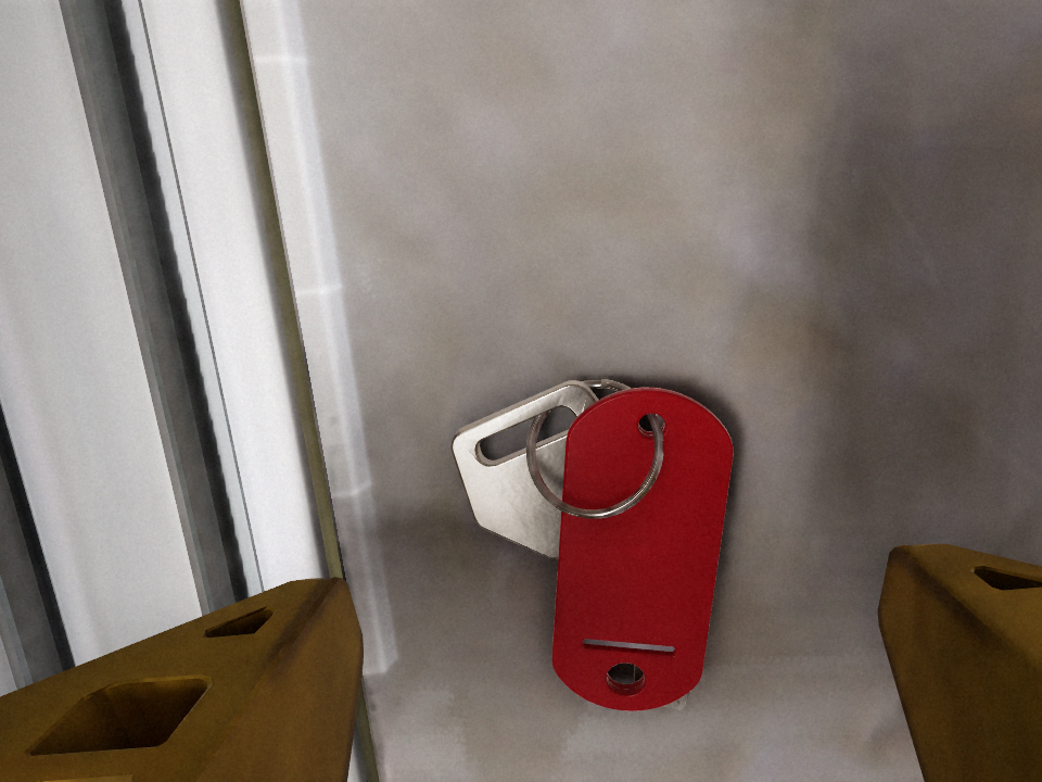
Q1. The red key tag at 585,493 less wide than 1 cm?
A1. no

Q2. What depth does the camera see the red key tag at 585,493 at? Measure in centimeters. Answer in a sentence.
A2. The red key tag at 585,493 is at a depth of 10.8 cm.

